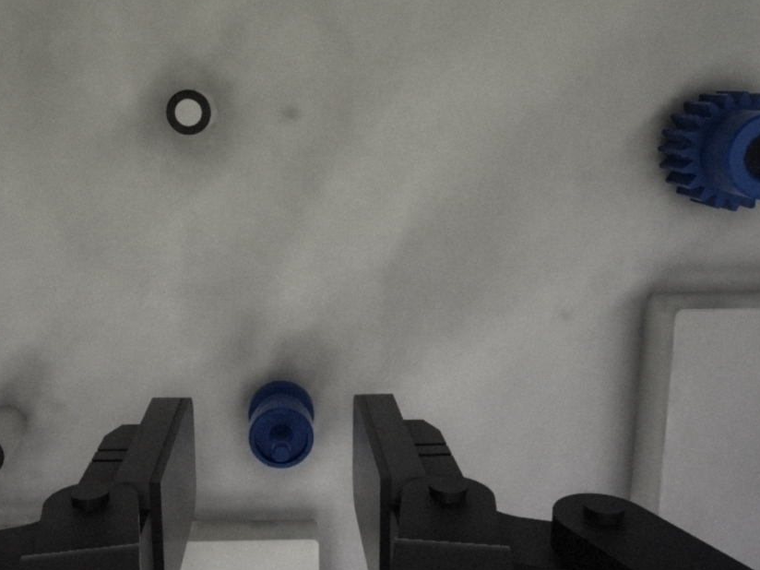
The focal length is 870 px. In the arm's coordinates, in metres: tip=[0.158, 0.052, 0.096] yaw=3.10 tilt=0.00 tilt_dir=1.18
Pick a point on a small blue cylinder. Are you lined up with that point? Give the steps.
Small blue cylinder: pixel (281, 419)
Going straight down, the gripper lands at: (274, 430)
Offset right in the picture ≈ 0.001 m
Offset up in the picture ≈ 0.002 m
Picture right, in the arm's axes = (cos(yaw), sin(yaw)) = (cos(3.10), sin(3.10)) = (-0.999, 0.042)
Picture up, in the arm's axes = (-sin(yaw), cos(yaw)) = (-0.042, -0.999)
Move = offset right × picture right + offset up × picture up = 0.001 × (-0.999, 0.042) + 0.002 × (-0.042, -0.999) = (-0.001, -0.002) m
Target = tip + move = (0.158, 0.052) + (-0.001, -0.002) = (0.157, 0.050) m
Length of the move = √((-0.001)² + (-0.002)²) = 0.002 m
Lined up (within 0.02 m)? 0.002 < 0.02, so yes
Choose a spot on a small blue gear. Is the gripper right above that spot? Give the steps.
Small blue gear: pixel (717, 152)
Going straight down, the gripper lands at: (274, 430)
Offset right in the picture ≈ 0.078 m
Offset up in the picture ≈ 0.052 m
Picture right, in the arm's axes = (cos(yaw), sin(yaw)) = (cos(3.10), sin(3.10)) = (-0.999, 0.042)
Picture up, in the arm's axes = (-sin(yaw), cos(yaw)) = (-0.042, -0.999)
Move = offset right × picture right + offset up × picture up = 0.078 × (-0.999, 0.042) + 0.052 × (-0.042, -0.999) = (-0.080, -0.049) m
Target = tip + move = (0.158, 0.052) + (-0.080, -0.049) = (0.078, 0.003) m
Length of the move = √((-0.080)² + (-0.049)²) = 0.094 m
Lined up (within 0.02 m)? 0.094 ≥ 0.02, so no
